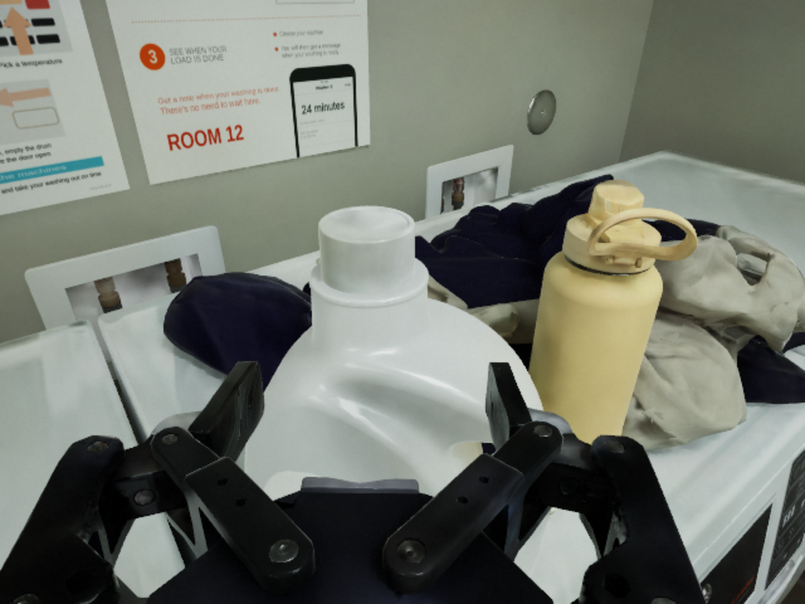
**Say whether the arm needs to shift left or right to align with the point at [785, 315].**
Right.

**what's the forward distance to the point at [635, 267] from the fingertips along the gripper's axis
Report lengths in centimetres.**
17.1 cm.

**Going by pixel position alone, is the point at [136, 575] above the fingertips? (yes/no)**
No.

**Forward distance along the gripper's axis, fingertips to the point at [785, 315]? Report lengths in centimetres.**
24.1 cm.

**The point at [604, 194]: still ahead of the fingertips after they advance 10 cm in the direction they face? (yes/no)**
Yes.

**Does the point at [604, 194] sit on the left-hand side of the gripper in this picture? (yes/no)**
No.

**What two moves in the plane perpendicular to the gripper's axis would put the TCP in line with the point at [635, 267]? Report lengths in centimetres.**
Right: 17.4 cm; down: 2.7 cm.

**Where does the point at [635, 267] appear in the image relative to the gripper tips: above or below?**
Above.

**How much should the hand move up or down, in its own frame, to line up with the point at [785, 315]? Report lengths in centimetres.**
Down: 10.0 cm.

